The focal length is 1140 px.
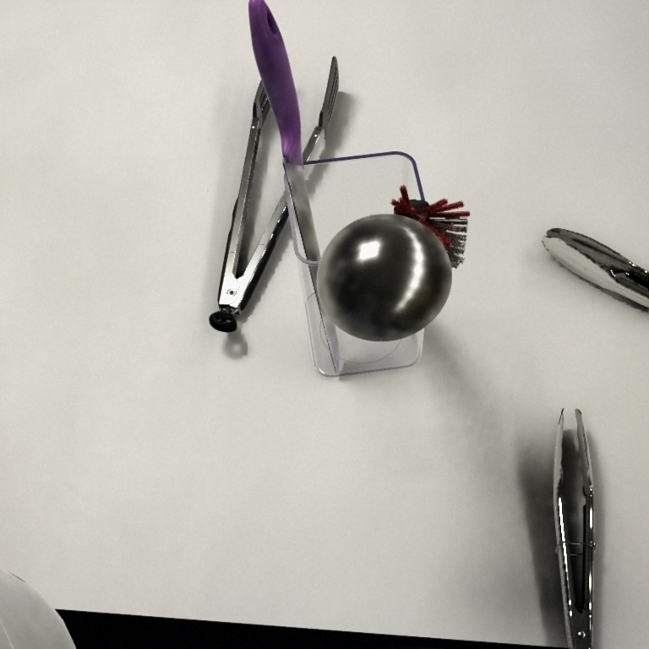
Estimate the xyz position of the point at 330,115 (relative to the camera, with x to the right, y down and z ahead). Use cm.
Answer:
(0.6, -21.3, 115.6)

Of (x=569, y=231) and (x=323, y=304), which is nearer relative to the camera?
(x=323, y=304)

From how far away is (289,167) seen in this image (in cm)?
87.9

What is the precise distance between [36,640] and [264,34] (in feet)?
1.69

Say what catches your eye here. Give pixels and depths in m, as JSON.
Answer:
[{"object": "silver ladle", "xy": [357, 281], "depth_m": 0.711}, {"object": "kitchen utensil", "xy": [413, 210], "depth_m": 0.760}, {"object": "purple handled utensil", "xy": [277, 88], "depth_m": 0.849}]

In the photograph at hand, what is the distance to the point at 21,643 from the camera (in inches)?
16.82

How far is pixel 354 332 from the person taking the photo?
725mm

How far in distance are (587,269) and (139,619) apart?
0.49 metres

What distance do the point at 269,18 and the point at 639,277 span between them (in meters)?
0.41

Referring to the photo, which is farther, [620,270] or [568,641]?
[620,270]

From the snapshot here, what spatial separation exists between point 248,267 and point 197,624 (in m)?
0.33

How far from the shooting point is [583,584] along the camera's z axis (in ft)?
2.81

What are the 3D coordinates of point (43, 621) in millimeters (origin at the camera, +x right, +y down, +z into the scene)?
(-110, 117, 445)

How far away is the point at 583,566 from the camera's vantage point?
865 mm

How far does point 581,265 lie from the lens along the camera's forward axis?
101.7cm

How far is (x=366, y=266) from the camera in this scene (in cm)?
71.0

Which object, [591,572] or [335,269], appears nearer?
[335,269]

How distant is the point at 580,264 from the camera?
1018mm
